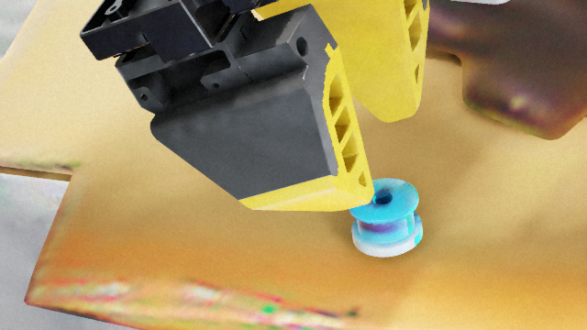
Of the pair the blue bobbin at pixel (388, 235) and the surface at (94, 126), the one farther out is the surface at (94, 126).
Of the pair the surface at (149, 78) and the surface at (524, 128), the one farther out is the surface at (524, 128).
Of the pair the surface at (15, 78) and the surface at (309, 314), the one farther out is the surface at (15, 78).
The camera is separated from the surface at (510, 269) by fifty-nine centimetres.
From the viewpoint of this photo, the surface at (528, 216) is sixty-one centimetres away.
